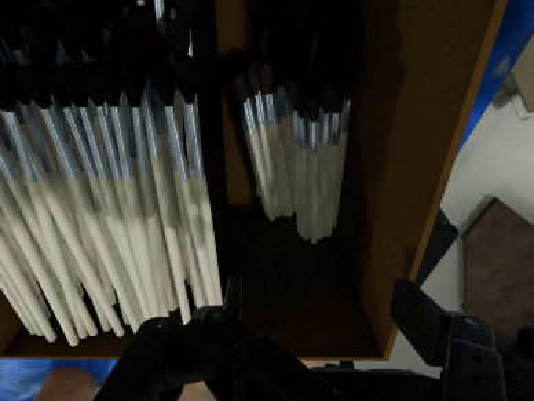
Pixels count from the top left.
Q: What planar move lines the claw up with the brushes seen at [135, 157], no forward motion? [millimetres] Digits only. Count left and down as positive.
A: 99, -64
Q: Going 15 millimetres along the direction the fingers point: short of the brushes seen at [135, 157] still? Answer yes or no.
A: yes
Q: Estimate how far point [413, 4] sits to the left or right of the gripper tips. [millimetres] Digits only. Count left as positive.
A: -57
